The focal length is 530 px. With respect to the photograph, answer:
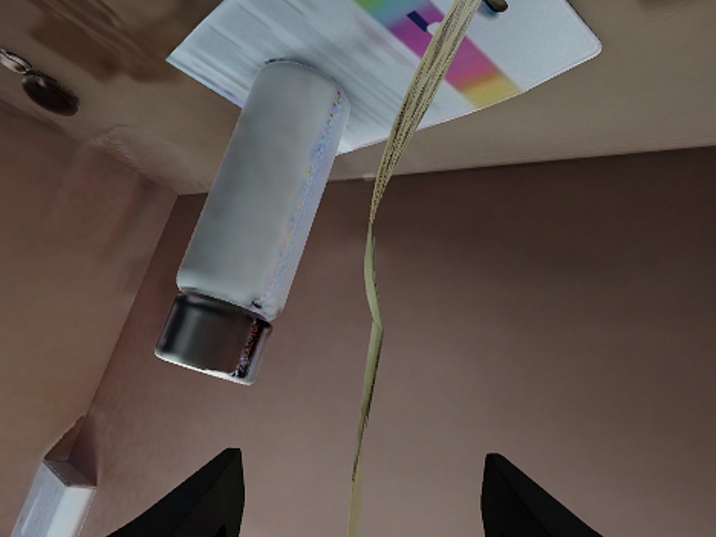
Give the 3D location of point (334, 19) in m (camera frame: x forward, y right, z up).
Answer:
(0.275, -0.012, 0.129)

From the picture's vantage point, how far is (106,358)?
24.91 inches

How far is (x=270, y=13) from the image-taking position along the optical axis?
0.936ft

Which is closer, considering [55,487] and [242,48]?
[242,48]

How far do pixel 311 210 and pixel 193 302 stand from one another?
0.288ft

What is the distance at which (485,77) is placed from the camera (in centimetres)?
28.3

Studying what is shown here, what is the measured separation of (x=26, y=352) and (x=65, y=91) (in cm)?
28.7

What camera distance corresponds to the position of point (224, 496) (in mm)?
96

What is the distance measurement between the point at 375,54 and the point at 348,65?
0.076 ft

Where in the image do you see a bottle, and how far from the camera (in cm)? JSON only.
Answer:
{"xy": [236, 257], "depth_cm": 28.8}

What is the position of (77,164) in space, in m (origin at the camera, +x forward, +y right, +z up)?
(0.596, -0.317, 0.117)

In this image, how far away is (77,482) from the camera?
540 millimetres

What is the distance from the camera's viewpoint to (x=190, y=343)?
278mm

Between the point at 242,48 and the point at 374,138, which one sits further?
the point at 374,138

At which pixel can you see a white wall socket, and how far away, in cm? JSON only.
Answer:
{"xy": [52, 490], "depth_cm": 54.0}

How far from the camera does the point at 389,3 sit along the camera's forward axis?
253 millimetres

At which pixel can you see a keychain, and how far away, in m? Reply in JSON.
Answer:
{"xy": [46, 95], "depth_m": 0.458}

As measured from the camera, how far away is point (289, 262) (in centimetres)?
30.8

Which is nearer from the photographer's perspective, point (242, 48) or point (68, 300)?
point (242, 48)

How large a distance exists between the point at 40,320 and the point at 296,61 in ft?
1.451
